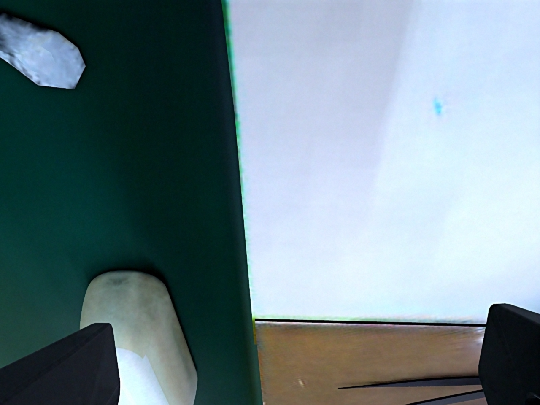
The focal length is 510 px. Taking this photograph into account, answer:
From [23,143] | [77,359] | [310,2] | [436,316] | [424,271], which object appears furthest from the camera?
[436,316]

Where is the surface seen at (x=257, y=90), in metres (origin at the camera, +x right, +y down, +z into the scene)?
(-0.004, -0.034, 0.153)

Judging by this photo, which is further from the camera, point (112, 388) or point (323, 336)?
point (323, 336)

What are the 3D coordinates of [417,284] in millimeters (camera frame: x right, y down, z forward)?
(65, 36, 222)

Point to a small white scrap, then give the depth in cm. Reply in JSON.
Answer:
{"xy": [27, 40], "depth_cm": 13.9}

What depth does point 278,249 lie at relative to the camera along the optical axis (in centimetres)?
20.6

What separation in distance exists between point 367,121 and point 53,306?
17.2 centimetres

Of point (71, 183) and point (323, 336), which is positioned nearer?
point (71, 183)

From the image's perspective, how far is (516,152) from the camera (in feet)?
0.555

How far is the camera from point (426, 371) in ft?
0.904

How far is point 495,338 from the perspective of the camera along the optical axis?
3.12 inches

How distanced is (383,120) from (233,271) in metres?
0.097

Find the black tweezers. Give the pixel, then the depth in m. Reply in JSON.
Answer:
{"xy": [461, 380], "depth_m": 0.278}

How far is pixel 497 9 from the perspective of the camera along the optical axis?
13.5cm

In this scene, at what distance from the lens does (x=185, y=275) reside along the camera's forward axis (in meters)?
0.222

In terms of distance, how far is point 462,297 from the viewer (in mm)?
229

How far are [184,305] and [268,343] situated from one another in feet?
0.160

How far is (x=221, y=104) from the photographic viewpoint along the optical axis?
0.159 metres

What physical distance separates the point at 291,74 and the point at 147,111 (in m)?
0.048
